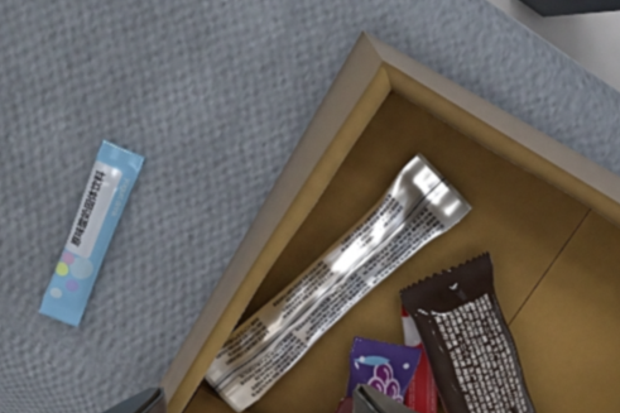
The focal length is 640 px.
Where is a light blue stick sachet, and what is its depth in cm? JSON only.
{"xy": [96, 200], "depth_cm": 32.7}
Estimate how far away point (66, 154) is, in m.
0.324
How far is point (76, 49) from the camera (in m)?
0.308
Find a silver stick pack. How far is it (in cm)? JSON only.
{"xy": [303, 311], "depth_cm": 30.7}
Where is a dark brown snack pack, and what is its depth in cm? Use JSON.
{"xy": [490, 407], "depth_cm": 31.2}
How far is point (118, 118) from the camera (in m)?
0.319
